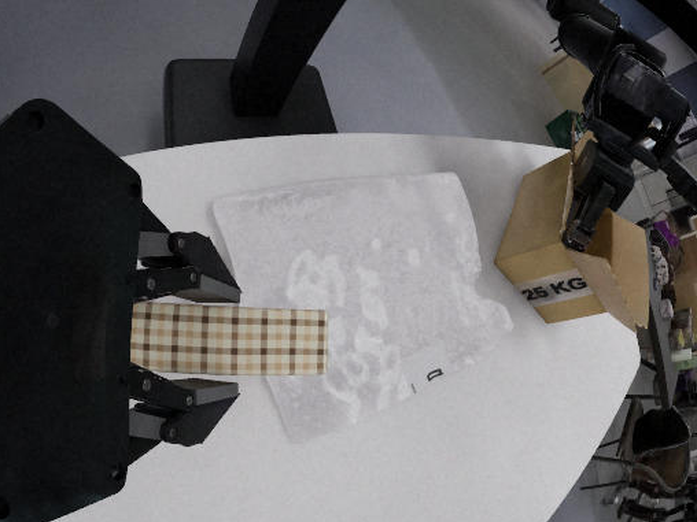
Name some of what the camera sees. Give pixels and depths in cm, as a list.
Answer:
- clear bubble wrap [386,314]: 30.0 cm
- brown cardboard box [604,276]: 27.8 cm
- beige plaid box [201,326]: 14.2 cm

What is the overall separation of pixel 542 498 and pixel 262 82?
42.58 inches

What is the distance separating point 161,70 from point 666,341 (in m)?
2.432

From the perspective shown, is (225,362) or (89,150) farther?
(225,362)

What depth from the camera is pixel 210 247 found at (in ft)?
0.444

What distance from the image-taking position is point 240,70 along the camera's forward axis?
84.7 cm

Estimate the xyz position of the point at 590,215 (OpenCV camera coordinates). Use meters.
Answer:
(0.245, -0.049, 0.286)

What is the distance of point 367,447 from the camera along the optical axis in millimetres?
270

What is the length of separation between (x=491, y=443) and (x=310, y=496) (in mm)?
222

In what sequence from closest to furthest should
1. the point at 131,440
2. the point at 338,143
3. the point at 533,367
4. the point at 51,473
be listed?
the point at 51,473 < the point at 131,440 < the point at 338,143 < the point at 533,367

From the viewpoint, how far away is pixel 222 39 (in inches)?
50.87

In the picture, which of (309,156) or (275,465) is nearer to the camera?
(275,465)

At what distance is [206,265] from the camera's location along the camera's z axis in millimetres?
132

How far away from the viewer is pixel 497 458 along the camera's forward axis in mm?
331

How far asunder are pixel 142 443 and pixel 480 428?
13.80 inches

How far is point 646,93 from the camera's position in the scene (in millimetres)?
210

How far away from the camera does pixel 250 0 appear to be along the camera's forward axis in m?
1.445

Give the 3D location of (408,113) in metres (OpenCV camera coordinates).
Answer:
(0.305, -0.793, 1.698)
